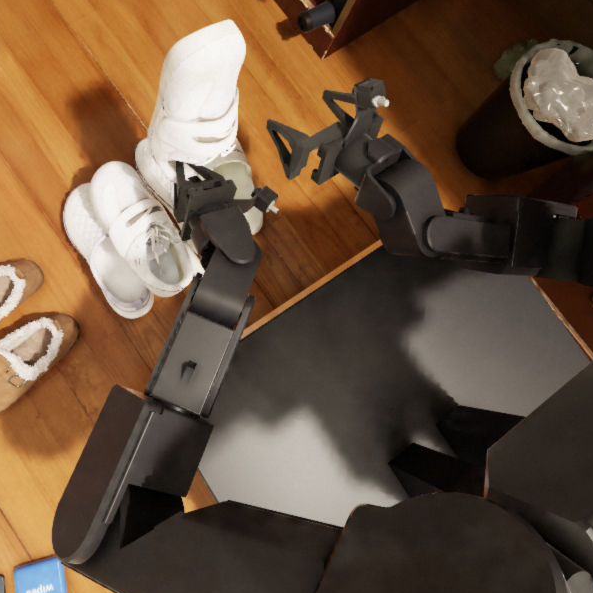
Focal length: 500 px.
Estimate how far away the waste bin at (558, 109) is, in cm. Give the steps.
Real size ≈ 20.7 cm
Opposite edges: (521, 57), (553, 161)
Size in pixels = √((553 - 521)² + (161 - 57)²) = 109 px
Depth = focal length · real size / size in pixels = 500 · 20.7 / 109 = 95.0 cm
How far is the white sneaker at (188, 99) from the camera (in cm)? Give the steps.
Real size ≈ 9.7 cm
Opposite edges: (157, 96), (237, 105)
Size in pixels = √((237 - 157)² + (105 - 96)²) = 81 px
Depth = focal length · real size / size in pixels = 500 · 9.7 / 81 = 59.9 cm
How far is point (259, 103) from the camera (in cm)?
109.8
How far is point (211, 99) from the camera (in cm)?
54.8
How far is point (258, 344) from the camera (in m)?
0.738
